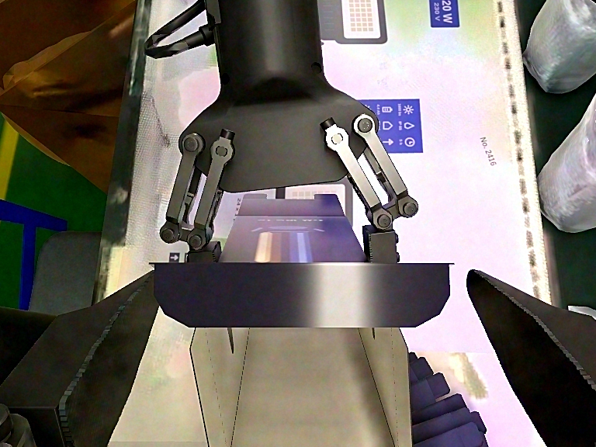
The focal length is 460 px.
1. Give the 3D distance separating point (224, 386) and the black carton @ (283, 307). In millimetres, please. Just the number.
121
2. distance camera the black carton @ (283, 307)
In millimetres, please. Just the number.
110
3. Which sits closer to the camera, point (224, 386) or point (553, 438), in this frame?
point (553, 438)
